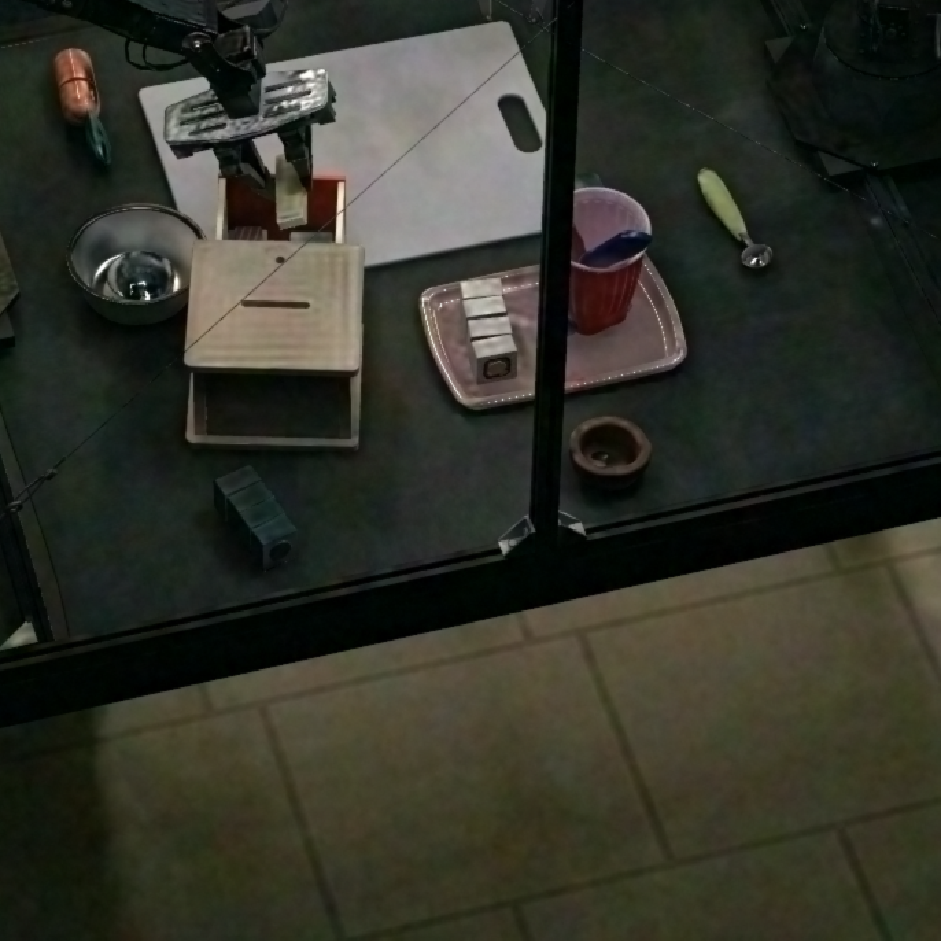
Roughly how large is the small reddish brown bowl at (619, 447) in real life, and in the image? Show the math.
Actual size ≈ 7.2 cm
Opposite edges: (568, 454), (651, 454)
Apparent size = 651 − 568 = 83 px
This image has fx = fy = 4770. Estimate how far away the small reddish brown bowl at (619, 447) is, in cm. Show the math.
Distance from the camera = focal length × actual size / apparent size = 4770 × 7.2 / 83 = 413.8 cm
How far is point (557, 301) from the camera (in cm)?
386.2
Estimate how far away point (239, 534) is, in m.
4.096
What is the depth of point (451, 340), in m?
4.266
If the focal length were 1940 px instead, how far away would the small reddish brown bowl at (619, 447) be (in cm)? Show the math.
Distance from the camera = focal length × actual size / apparent size = 1940 × 7.2 / 83 = 168.3 cm
